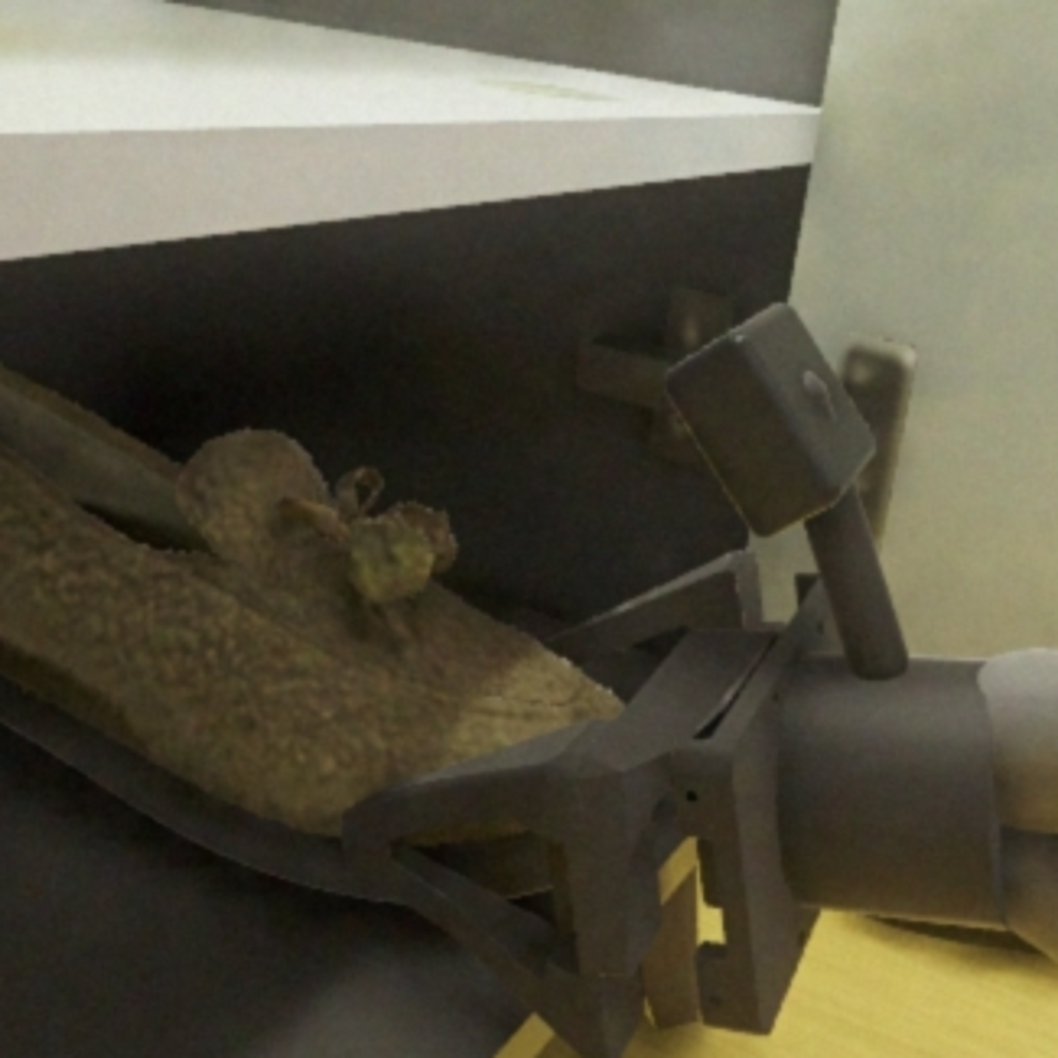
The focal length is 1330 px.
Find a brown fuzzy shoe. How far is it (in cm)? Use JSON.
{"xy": [236, 600], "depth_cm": 32.0}
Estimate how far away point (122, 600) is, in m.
0.32
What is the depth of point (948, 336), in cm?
38.5
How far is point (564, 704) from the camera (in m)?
0.33
